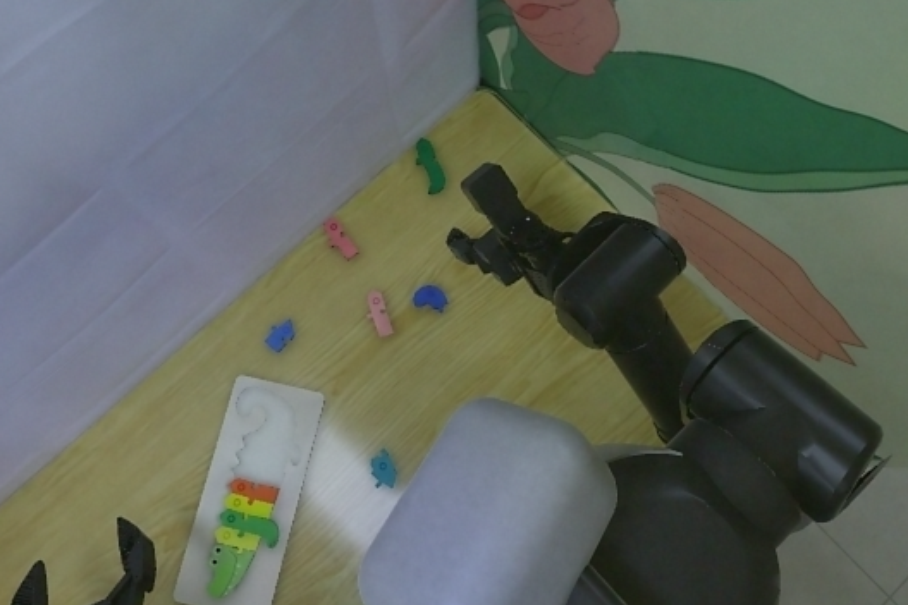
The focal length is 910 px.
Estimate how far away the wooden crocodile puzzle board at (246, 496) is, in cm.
122.0
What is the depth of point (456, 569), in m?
0.50
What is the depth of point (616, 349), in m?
0.92
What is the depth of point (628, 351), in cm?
91.3
